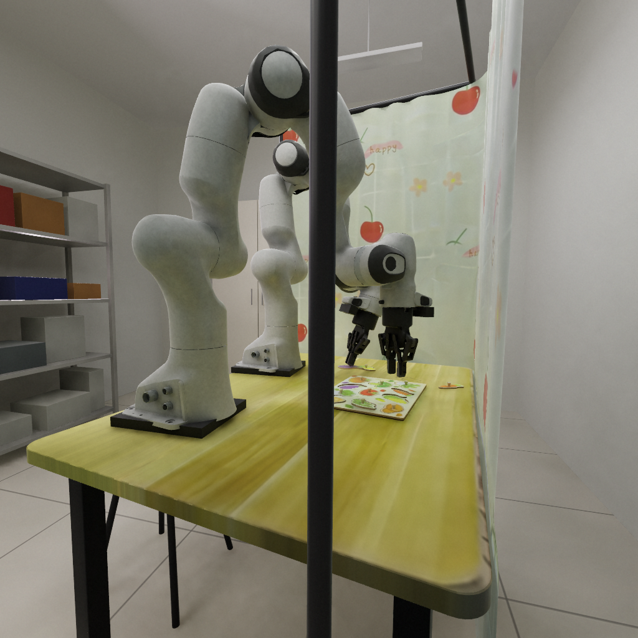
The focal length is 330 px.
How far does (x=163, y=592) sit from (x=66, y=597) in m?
0.308

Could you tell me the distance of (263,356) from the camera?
3.559ft

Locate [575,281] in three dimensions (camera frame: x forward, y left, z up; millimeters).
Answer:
(1941, -1491, 219)

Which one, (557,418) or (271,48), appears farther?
(557,418)

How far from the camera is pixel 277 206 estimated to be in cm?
105.3

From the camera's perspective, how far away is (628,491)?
1433mm

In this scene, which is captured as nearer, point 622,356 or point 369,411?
point 369,411

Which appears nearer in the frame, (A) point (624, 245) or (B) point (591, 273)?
(A) point (624, 245)

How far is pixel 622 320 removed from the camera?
1.506 m

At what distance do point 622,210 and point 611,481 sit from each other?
1254 millimetres

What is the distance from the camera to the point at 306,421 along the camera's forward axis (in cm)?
68.8

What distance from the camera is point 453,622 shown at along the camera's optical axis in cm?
102.3

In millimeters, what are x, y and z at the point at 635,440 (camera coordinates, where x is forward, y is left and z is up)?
(1399, -1328, -508)

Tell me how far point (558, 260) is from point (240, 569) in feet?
8.014

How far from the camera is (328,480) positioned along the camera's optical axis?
0.270 m

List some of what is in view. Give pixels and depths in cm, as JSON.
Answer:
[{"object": "white vegetable puzzle board", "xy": [396, 390], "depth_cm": 89.6}]

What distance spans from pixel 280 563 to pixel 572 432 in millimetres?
1763

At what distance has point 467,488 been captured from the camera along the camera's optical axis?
1.488 feet
